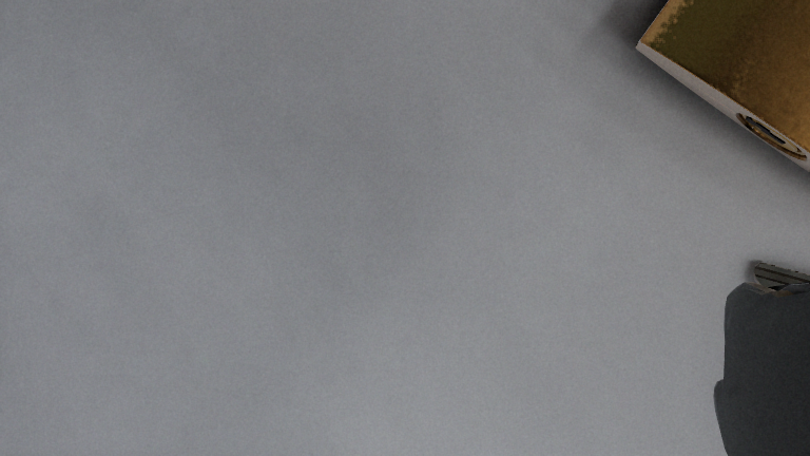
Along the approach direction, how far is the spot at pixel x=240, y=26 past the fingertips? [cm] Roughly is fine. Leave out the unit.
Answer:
10
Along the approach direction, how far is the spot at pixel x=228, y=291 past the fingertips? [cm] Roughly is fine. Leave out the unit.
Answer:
7
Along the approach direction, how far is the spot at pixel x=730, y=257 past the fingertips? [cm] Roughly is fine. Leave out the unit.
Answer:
6
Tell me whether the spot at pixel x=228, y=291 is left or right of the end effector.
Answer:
left
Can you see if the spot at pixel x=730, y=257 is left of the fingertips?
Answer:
no
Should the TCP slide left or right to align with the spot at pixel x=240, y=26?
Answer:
left
